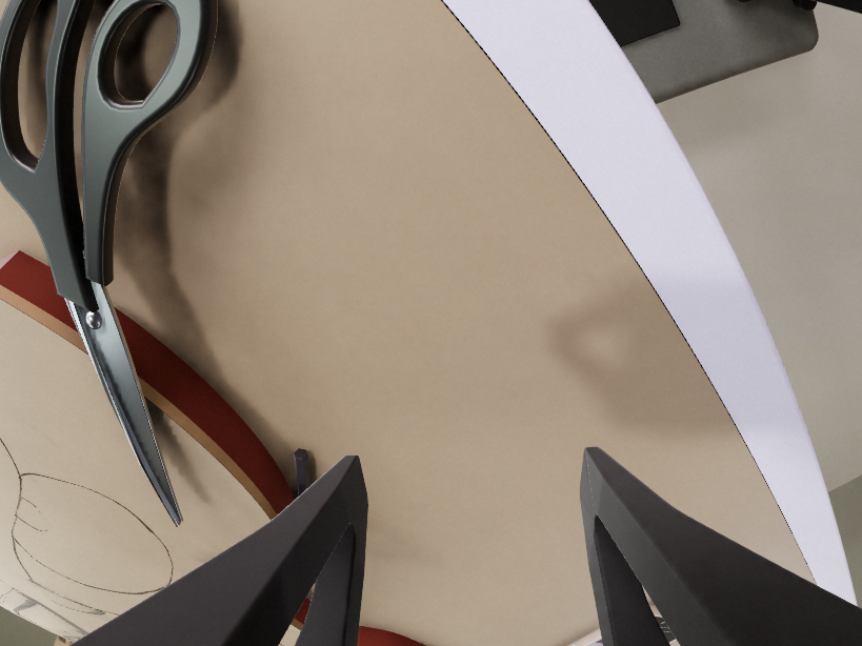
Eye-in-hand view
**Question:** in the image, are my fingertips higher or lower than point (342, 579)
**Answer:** In the image, the fingertips appear higher than point (342, 579).

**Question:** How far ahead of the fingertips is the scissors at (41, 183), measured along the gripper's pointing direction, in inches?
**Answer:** Looks like 2.1 in.

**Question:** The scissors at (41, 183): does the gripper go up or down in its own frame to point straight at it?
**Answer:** It's up in the gripper's frame.

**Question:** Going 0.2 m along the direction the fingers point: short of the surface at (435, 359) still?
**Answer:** no

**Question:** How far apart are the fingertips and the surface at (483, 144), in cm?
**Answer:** Approximately 9.2 cm.

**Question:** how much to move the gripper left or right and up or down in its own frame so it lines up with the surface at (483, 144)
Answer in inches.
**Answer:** The in-plane displacement from the gripper axis to the surface at (483, 144) amounts to 0.2 in to the right and 2.2 in up.

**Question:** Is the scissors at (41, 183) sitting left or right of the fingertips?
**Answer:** Looks like left.

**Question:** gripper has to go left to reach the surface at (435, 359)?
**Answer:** yes

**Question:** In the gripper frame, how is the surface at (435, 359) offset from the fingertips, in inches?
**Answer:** You'd move 0.5 in to the left, 1.0 in down and 3.5 in forward.

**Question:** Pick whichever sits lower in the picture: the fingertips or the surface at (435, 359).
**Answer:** The fingertips are lower in the picture.

